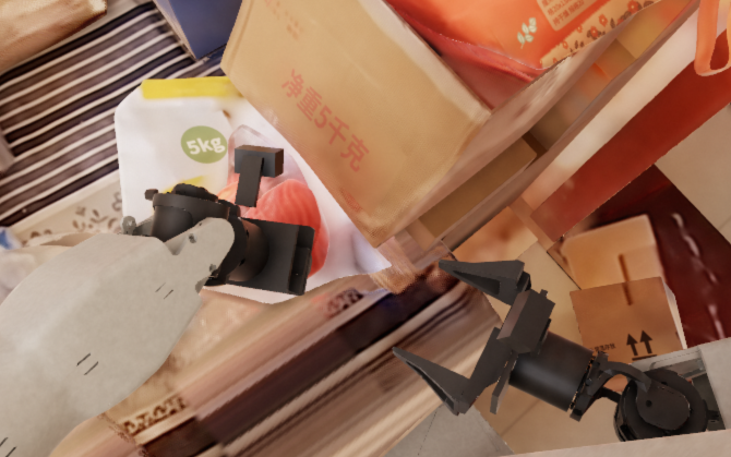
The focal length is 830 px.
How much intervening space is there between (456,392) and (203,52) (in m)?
0.57

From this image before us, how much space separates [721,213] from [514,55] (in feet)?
3.44

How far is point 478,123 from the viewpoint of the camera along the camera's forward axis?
0.69 meters

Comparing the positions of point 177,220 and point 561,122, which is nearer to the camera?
point 177,220

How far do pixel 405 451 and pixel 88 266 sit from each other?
2.186 feet

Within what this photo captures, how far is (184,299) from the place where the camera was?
2.030 feet

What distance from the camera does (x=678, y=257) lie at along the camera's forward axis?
1.55 meters

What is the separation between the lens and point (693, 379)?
728 millimetres

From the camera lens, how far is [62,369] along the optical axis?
55.4 centimetres

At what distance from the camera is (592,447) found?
43.1 cm

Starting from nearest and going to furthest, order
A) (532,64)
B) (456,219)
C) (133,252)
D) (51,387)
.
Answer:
(51,387) < (133,252) < (532,64) < (456,219)

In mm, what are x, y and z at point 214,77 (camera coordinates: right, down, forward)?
(-187, -187, 1025)

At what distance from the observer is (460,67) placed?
850mm

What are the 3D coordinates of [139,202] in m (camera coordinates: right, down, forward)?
(-0.261, -0.030, 0.952)

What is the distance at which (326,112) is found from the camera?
82.6cm

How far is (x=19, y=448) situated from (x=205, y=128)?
54.5cm

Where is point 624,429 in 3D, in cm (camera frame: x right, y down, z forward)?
(20.9, 16.2, 68.0)

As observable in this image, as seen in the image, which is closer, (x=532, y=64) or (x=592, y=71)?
(x=532, y=64)

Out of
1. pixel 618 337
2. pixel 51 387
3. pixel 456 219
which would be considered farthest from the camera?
pixel 618 337

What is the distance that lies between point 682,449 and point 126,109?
799 millimetres

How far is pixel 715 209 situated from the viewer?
5.224ft

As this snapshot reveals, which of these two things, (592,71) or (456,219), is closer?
(592,71)

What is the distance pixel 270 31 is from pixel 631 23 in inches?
15.01
